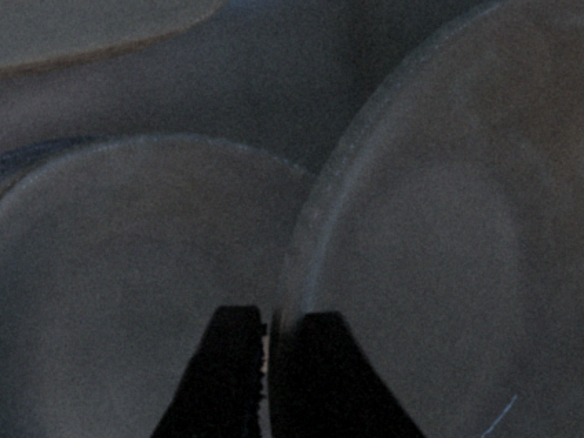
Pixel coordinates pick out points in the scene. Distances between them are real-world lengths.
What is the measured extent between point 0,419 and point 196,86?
0.138 m

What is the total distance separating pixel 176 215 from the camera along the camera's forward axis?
0.225m

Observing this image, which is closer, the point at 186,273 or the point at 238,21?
the point at 186,273

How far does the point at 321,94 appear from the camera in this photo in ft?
1.029

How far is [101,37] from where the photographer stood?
20.4 centimetres

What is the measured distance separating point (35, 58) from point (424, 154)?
3.90 inches

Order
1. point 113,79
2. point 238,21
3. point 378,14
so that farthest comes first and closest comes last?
point 378,14 > point 238,21 > point 113,79

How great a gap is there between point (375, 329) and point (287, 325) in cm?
5.8

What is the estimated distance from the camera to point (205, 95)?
0.935 ft

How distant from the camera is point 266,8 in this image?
0.298m

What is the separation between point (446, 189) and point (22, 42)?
110mm

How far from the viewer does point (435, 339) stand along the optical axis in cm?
17.7

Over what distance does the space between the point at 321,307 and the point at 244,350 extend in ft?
0.191

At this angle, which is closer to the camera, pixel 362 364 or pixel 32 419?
pixel 362 364

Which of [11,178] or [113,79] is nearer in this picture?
[11,178]

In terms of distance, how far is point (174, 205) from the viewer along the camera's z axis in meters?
0.221

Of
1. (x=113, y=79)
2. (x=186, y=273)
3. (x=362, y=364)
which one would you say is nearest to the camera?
(x=362, y=364)

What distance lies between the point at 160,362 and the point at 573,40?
14.0 centimetres

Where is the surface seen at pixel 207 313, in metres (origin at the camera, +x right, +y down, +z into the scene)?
(-0.026, 0.029, 0.240)

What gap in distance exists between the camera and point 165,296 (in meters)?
0.230

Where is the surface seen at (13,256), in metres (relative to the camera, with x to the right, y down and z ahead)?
(-0.065, 0.009, 0.180)

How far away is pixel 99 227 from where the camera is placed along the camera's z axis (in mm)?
211

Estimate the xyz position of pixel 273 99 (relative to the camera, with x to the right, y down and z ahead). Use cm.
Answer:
(-0.7, -4.5, 30.2)
